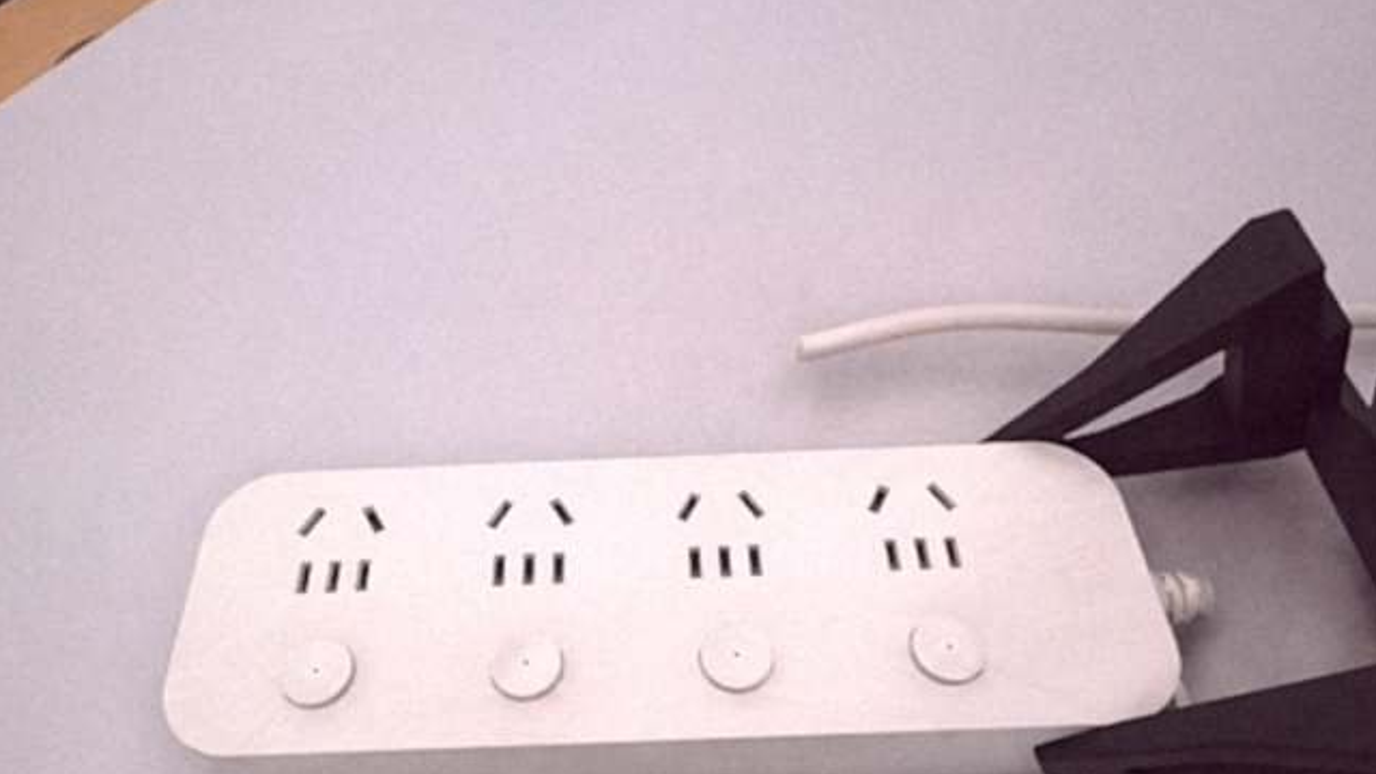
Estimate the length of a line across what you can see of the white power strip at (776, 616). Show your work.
True span ≈ 22.1 cm
Endpoints: (176, 638), (1214, 601)
Apparent span = √((1214 - 176)² + (638 - 601)²) = 1039 px
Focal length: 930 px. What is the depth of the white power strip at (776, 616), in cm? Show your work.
Depth = focal length × true span / apparent span = 930 × 22.1 / 1039 = 19.8 cm
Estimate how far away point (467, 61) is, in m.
0.36
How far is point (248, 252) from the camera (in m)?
0.30
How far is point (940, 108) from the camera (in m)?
0.33
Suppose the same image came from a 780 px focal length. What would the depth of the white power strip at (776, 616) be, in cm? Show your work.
Depth = focal length × true span / apparent span = 780 × 22.1 / 1039 = 16.6 cm
